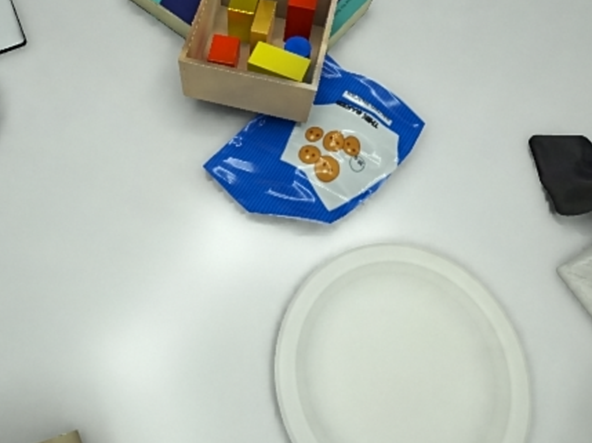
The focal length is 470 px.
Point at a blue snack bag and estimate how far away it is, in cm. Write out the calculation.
Position in the image: (315, 180)
Edge pixels: (251, 212), (386, 88)
Apparent size = sqrt((386 - 251)**2 + (212 - 88)**2) = 183 px
True size ~ 19.7 cm
Distance from the camera = focal length * true size / apparent size = 470 * 19.7 / 183 = 50.6 cm
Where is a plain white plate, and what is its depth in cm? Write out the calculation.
Position in the image: (387, 439)
Edge pixels: (292, 441), (514, 330)
Apparent size = sqrt((514 - 292)**2 + (441 - 330)**2) = 248 px
True size ~ 22.0 cm
Distance from the camera = focal length * true size / apparent size = 470 * 22.0 / 248 = 41.7 cm
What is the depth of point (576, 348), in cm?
43.1
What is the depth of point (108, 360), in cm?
41.5
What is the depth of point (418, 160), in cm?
50.8
